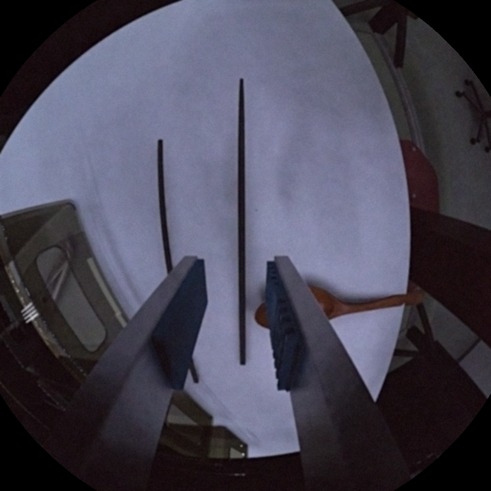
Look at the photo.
Query: Does the extended centerline of the gripper come within 4cm of the black chopstick near x=240, y=205?
Result: yep
Query: How much left-right adjustment before the fingers are lined up with the brown wooden spoon near x=335, y=309, in cm?
Result: 7.5cm to the right
Query: Does the hand's line of travel pass the point at x=394, y=242 at a distance of 5cm or less?
Result: nope
Query: What's the left-right and up-down distance between where the gripper is pointing and the point at x=360, y=284, in cm?
Result: 9.9cm to the right, then 3.4cm down
